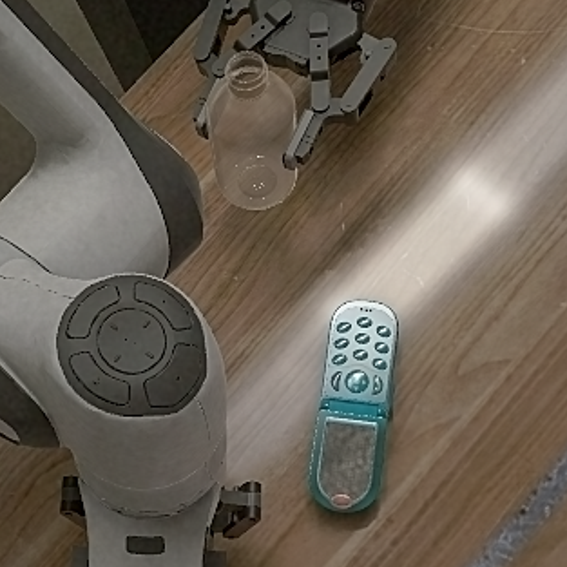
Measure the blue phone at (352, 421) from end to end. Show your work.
Actual span ≈ 16.0 cm
Edges: (340, 512), (370, 301)
Apparent span = √((370 - 340)² + (512 - 301)²) = 213 px
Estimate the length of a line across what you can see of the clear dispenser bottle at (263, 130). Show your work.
Actual span ≈ 5.7 cm
Edges: (208, 130), (294, 130)
Apparent span = 294 - 208 = 86 px
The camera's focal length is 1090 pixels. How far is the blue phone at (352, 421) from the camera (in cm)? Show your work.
Distance from the camera = focal length × actual span / apparent span = 1090 × 16.0 / 213 = 81.9 cm
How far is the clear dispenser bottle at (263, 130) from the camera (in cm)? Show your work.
Distance from the camera = focal length × actual span / apparent span = 1090 × 5.7 / 86 = 72.2 cm
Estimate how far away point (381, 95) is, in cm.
88.8
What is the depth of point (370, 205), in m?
0.864
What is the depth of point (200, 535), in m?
0.605
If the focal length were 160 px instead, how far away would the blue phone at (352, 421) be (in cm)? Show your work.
Distance from the camera = focal length × actual span / apparent span = 160 × 16.0 / 213 = 12.0 cm
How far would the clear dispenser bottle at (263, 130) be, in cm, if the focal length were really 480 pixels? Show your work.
Distance from the camera = focal length × actual span / apparent span = 480 × 5.7 / 86 = 31.8 cm
